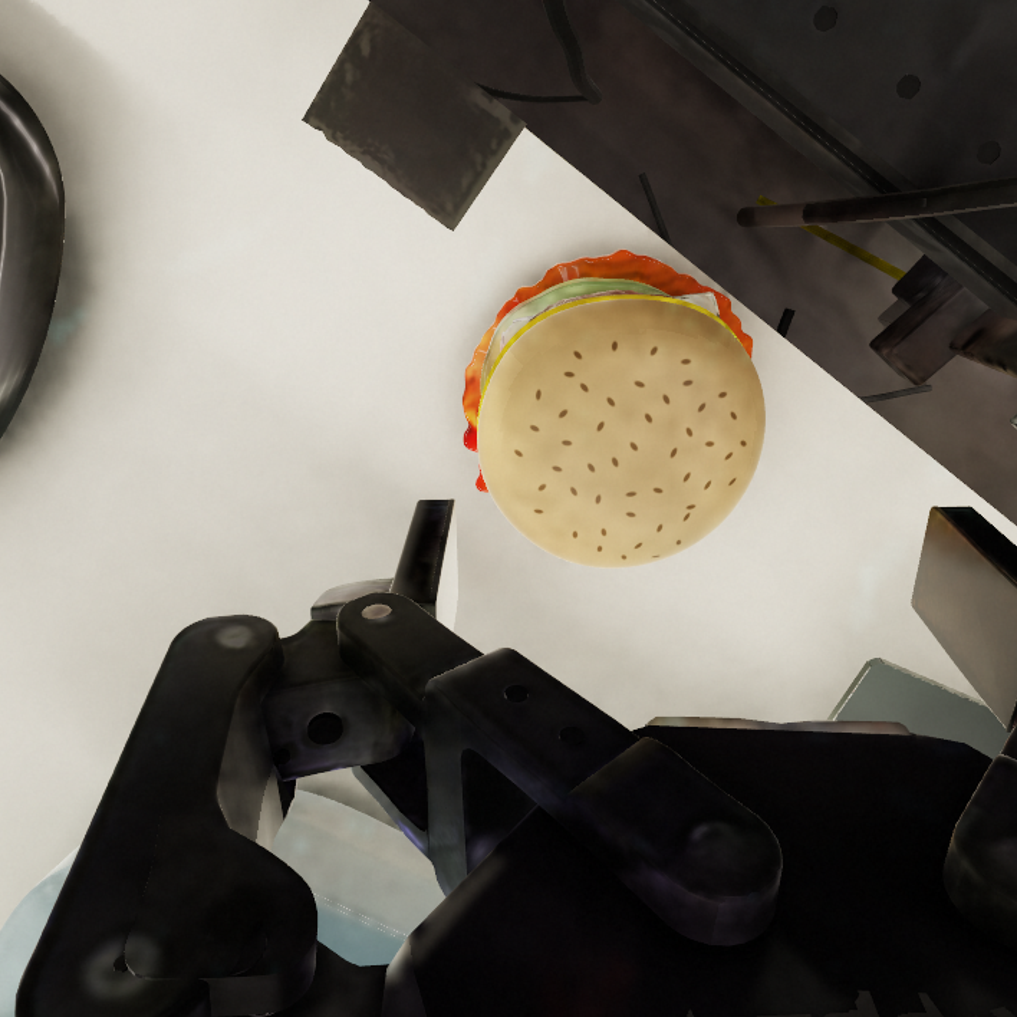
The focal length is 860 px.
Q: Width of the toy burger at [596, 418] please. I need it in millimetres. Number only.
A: 79
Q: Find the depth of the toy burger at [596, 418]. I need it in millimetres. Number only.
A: 188
